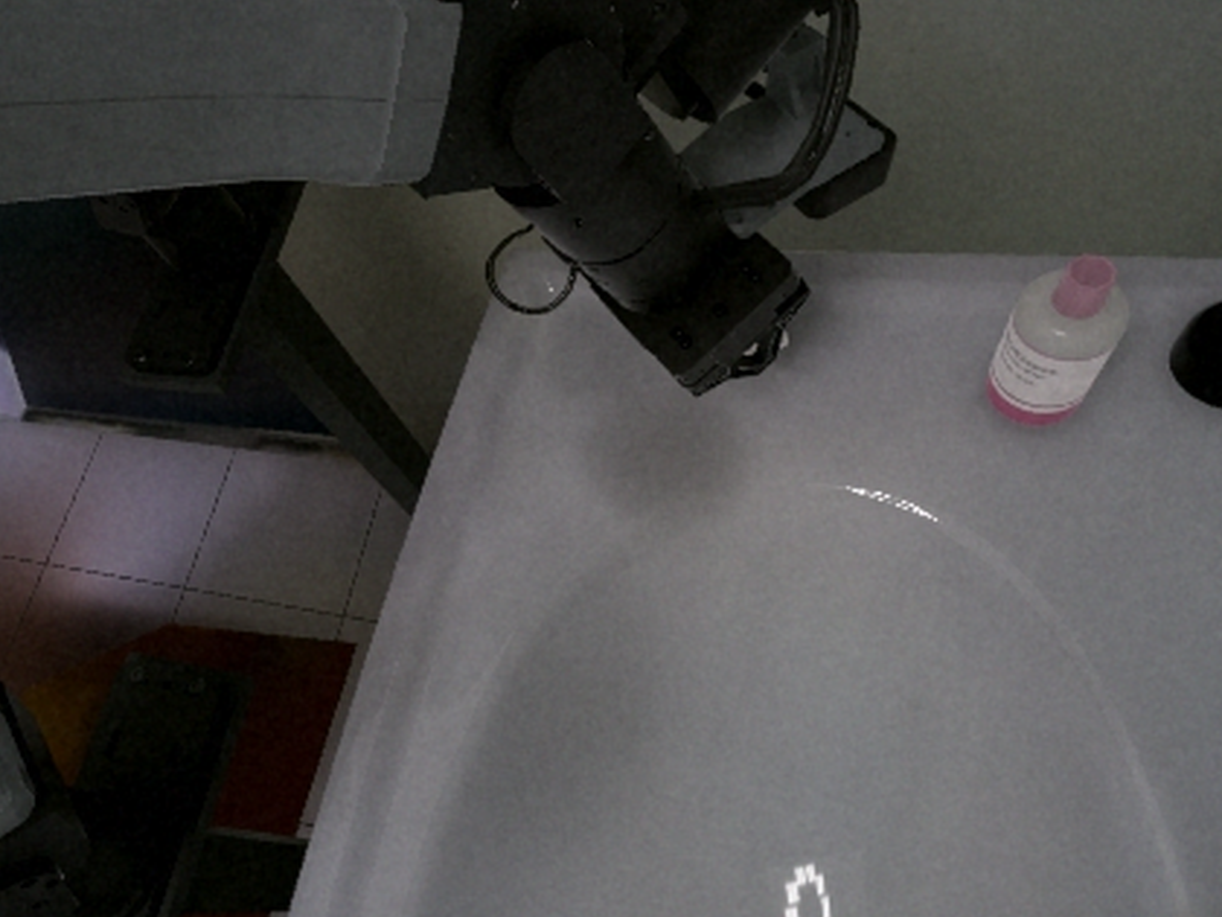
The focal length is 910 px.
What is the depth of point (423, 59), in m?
0.222
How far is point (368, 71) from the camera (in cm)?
21.7
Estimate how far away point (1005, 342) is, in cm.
42.7
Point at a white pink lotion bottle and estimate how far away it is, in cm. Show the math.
Position in the image: (1051, 312)
Edges: (1012, 310), (1102, 366)
Size in pixels = sqrt((1102 - 1012)^2 + (366 - 310)^2) = 106 px
Physical size: about 4.4 cm
Depth = focal length * physical size / size in pixels = 910 * 4.4 / 106 = 37.8 cm
